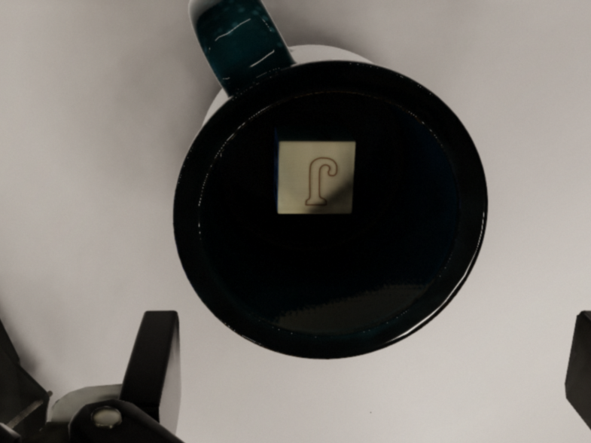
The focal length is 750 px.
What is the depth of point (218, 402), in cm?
37.7
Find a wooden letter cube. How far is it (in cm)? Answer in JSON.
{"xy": [322, 155], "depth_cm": 28.6}
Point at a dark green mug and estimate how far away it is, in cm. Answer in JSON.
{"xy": [345, 267], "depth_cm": 30.8}
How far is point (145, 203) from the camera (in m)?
0.340
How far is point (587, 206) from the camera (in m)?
0.339
